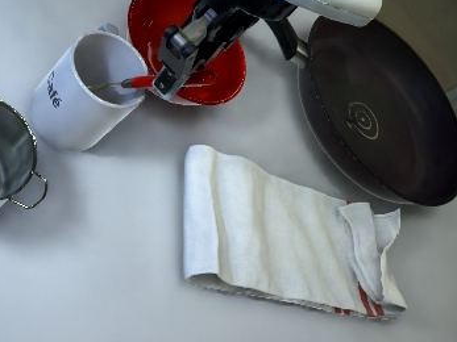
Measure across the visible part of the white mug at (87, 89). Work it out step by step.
True size ≈ 12.3 cm
Opposite edges: (39, 133), (134, 47)
Size in the image = sqrt((134 - 39)^2 + (133 - 47)^2) = 128 px
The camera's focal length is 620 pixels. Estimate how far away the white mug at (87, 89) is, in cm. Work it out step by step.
Depth = focal length * true size / size in the image = 620 * 12.3 / 128 = 59.6 cm
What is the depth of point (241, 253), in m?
0.635
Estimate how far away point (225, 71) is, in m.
0.749
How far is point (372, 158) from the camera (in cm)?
88.2
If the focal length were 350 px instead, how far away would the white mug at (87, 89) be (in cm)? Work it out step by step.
Depth = focal length * true size / size in the image = 350 * 12.3 / 128 = 33.6 cm
